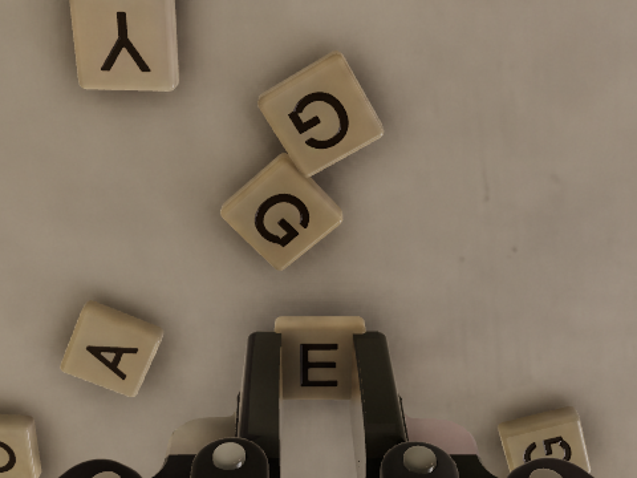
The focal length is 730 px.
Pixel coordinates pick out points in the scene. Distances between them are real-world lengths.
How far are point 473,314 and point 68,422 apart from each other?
104 mm

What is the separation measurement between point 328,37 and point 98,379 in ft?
0.309

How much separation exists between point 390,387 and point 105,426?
3.33 inches

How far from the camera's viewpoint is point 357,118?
144 mm

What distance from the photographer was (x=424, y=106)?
5.85 inches

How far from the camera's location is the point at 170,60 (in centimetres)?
13.9

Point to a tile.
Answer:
[122, 347]

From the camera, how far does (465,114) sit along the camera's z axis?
0.490 ft

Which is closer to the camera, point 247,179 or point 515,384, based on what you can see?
point 247,179

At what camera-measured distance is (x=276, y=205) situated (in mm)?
152

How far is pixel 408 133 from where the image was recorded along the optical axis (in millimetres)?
151

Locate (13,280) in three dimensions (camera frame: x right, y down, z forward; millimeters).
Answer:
(-70, 10, 166)

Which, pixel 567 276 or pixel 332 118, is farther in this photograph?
pixel 567 276

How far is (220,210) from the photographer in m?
0.154

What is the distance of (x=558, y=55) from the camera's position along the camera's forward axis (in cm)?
14.4

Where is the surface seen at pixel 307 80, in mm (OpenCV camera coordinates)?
(-2, -31, 141)

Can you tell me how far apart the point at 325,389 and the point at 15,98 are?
89mm
